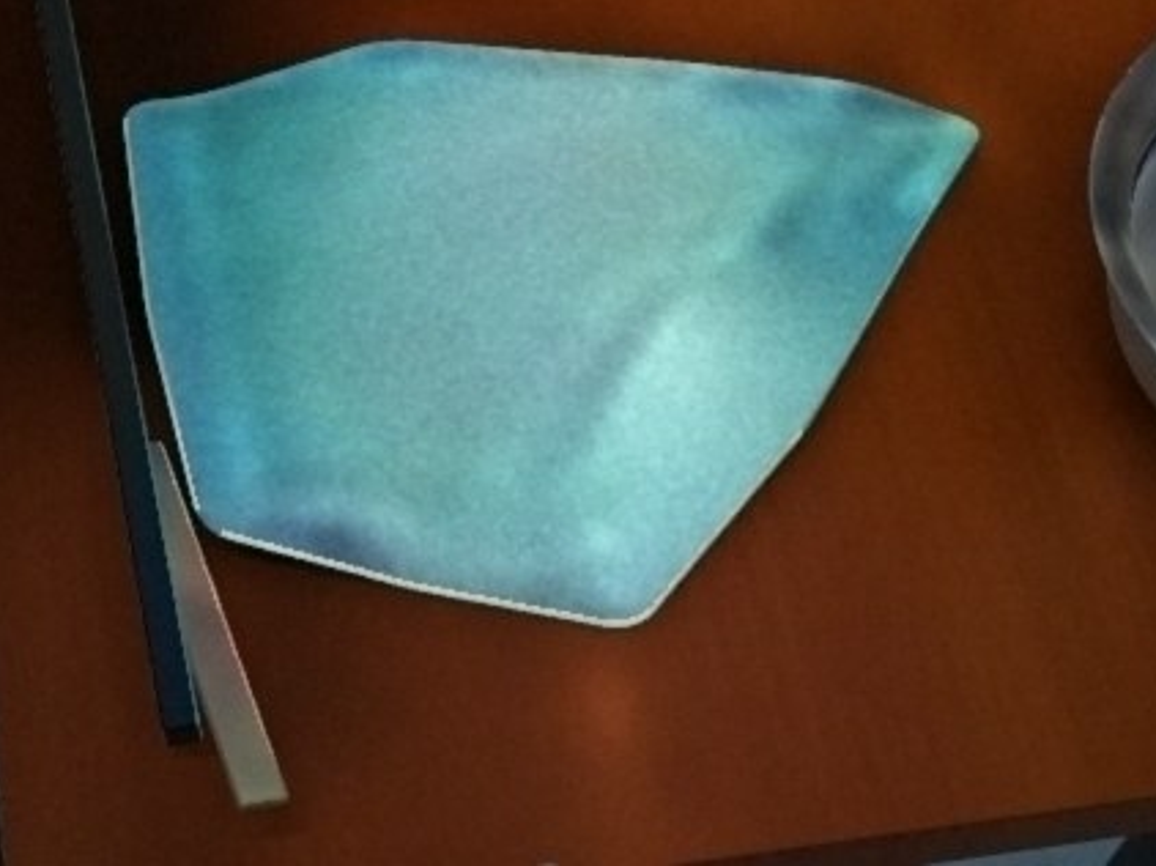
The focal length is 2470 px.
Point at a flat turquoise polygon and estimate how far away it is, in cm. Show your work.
Location: (625, 313)
Opposite edges: (142, 286), (843, 367)
Apparent size = sqrt((843 - 142)^2 + (367 - 286)^2) = 706 px
Real size: about 12.3 cm
Depth = focal length * real size / apparent size = 2470 * 12.3 / 706 = 43.0 cm
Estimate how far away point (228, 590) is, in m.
0.41
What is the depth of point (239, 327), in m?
0.43
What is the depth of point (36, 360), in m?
0.43
